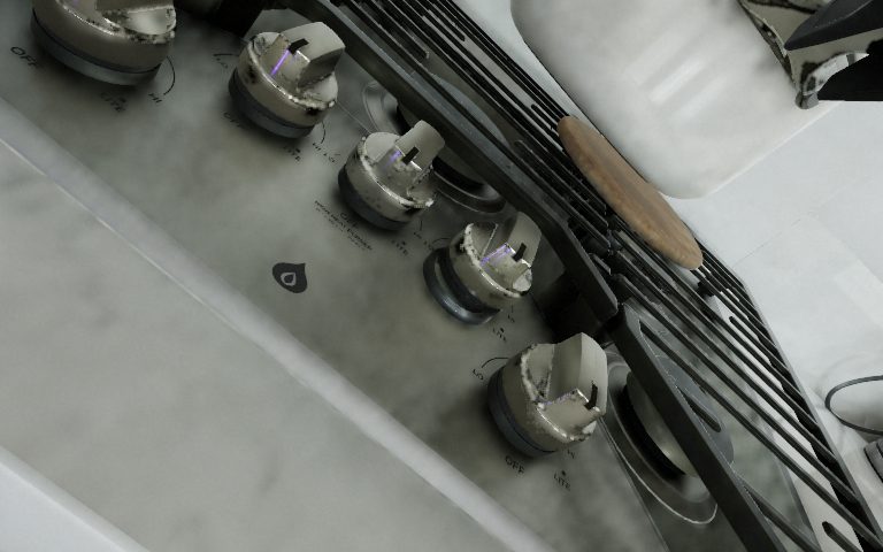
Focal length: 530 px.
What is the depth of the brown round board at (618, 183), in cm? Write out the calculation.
Real size ≈ 17.2 cm
Edges: (558, 123), (700, 265)
Size in the image = √((700 - 558)² + (265 - 123)²) = 201 px
Depth = focal length · real size / size in the image = 530 · 17.2 / 201 = 45.4 cm
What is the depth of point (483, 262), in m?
0.231
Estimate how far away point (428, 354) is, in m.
0.209
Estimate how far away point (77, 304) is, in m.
0.142
